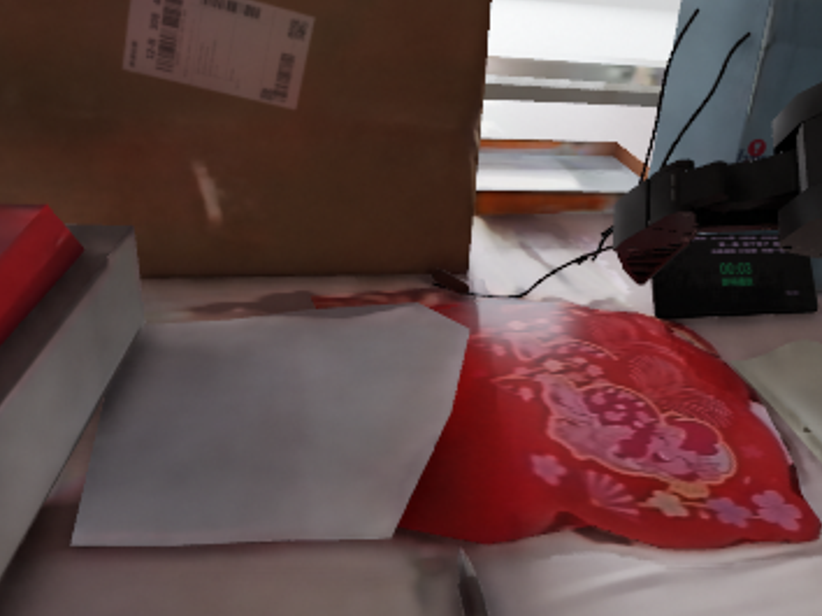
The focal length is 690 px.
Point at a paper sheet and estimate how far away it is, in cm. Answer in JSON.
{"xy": [207, 470], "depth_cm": 36.5}
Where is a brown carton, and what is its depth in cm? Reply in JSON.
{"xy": [159, 110], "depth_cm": 50.6}
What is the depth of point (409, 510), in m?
0.357
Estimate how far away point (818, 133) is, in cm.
25.3
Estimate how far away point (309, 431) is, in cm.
39.2
